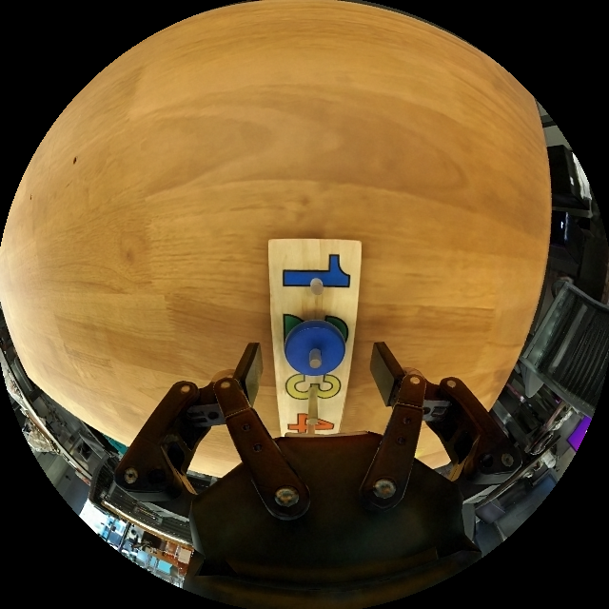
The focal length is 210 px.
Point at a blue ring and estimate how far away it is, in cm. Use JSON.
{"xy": [293, 351], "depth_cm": 12.7}
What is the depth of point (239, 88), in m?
0.087
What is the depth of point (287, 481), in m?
0.042
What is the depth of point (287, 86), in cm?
8.8
